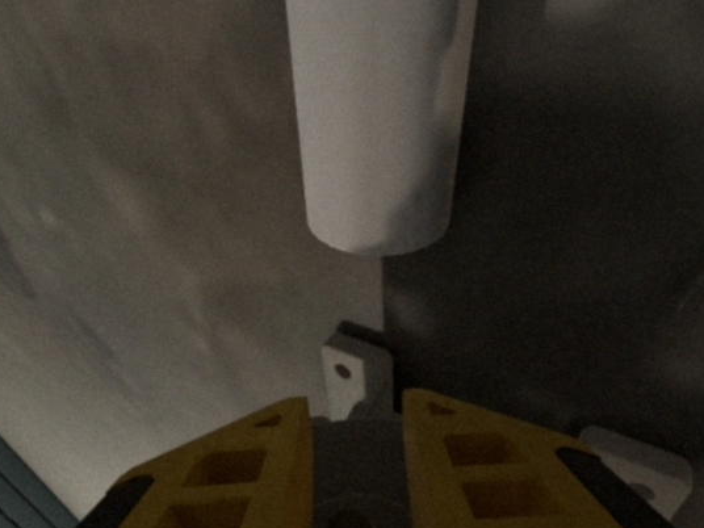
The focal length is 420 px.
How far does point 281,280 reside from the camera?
209mm

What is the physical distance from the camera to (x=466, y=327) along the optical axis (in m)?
0.16

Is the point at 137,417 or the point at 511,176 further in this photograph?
the point at 137,417

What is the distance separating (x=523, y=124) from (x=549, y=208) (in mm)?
26

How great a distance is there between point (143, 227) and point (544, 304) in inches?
8.72

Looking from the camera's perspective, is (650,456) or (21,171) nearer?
(650,456)

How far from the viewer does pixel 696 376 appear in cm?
12.5

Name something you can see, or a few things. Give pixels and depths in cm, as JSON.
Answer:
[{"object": "white cylinder", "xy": [356, 30], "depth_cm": 8.4}]

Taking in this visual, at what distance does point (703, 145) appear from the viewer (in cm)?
9.9

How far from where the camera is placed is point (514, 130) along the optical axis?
119 millimetres

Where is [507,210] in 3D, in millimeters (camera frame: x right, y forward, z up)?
(48, 131, 16)

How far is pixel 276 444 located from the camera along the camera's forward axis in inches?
2.66

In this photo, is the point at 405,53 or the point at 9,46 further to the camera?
the point at 9,46

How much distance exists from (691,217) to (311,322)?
0.16 metres

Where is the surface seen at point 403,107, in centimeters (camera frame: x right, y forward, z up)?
(1.1, 9.2, 3.3)

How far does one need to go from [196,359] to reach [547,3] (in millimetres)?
296

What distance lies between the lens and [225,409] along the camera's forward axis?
33.2 centimetres

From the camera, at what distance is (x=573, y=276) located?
5.13 inches
